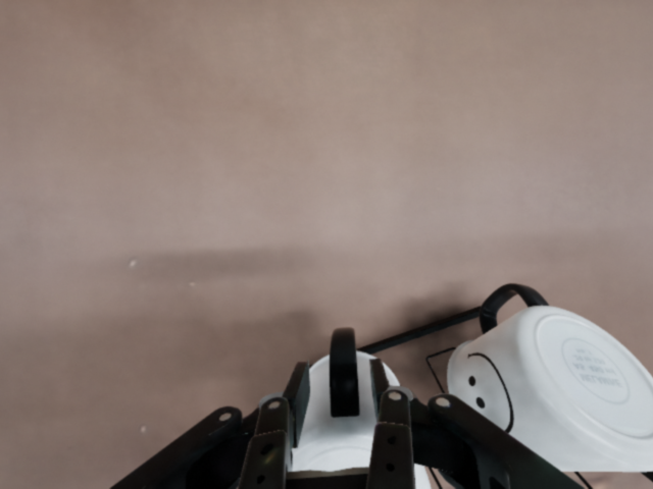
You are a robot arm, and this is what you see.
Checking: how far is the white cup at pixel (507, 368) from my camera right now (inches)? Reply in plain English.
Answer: From where the picture was taken, the white cup at pixel (507, 368) is about 5.4 in away.
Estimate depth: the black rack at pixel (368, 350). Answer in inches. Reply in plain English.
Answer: The z-distance from the camera to the black rack at pixel (368, 350) is 10.1 in.
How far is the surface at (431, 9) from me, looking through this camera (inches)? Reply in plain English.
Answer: Judging by eye, the surface at (431, 9) is 9.8 in from the camera.
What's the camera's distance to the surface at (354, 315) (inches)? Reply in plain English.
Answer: Relative to the camera, the surface at (354, 315) sits at a depth of 10.5 in.
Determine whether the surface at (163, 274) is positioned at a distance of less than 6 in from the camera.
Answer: no
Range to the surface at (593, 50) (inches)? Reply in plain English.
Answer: The surface at (593, 50) sits 9.5 in from the camera.
